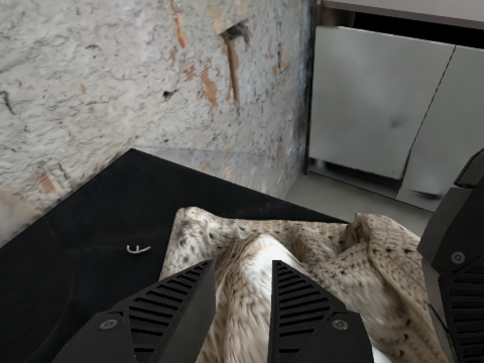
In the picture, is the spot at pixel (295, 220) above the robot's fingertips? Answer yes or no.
Yes
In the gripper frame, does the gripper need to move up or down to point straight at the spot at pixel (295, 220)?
Down
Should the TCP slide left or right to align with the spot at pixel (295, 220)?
Right
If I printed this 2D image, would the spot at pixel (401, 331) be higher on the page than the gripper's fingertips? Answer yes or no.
No
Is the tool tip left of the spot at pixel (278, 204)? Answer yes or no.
Yes
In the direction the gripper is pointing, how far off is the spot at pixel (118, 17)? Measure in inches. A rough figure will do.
11in
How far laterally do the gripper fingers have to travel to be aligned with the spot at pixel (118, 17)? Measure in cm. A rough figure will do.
Left by 20cm
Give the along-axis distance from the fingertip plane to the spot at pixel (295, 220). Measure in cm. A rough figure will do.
22cm
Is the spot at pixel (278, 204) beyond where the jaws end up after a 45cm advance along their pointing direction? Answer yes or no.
No
